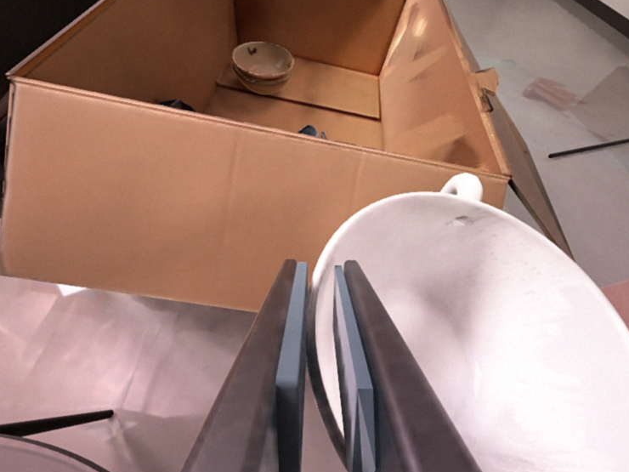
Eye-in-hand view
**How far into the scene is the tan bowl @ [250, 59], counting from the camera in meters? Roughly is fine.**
0.59 m.

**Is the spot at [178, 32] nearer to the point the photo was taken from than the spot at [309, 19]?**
Yep.

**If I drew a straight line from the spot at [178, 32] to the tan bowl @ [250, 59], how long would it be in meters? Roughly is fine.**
0.21 m.

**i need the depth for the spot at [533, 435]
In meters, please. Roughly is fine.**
0.08 m.

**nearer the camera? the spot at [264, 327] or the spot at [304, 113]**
The spot at [264, 327].

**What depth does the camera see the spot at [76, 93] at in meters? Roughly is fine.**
0.19 m.

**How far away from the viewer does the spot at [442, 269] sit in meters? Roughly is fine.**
0.12 m.

